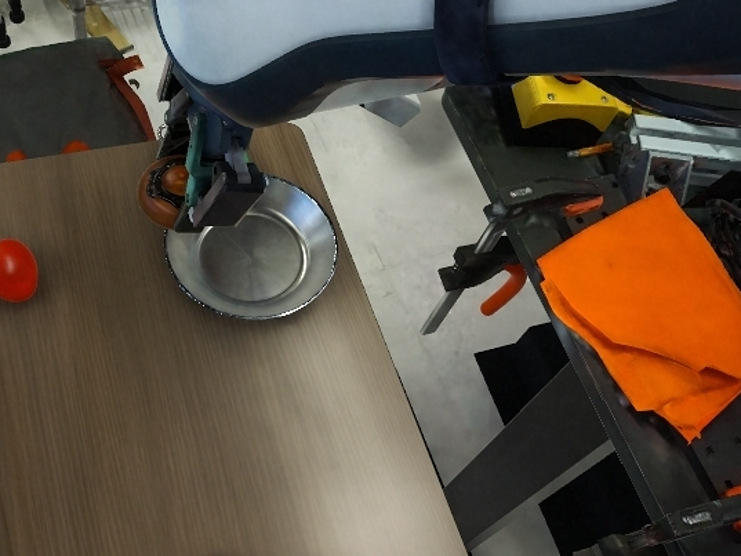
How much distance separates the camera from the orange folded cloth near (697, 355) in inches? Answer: 23.1
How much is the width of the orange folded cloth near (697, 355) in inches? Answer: 6.5
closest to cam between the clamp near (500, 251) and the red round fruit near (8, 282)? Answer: red round fruit
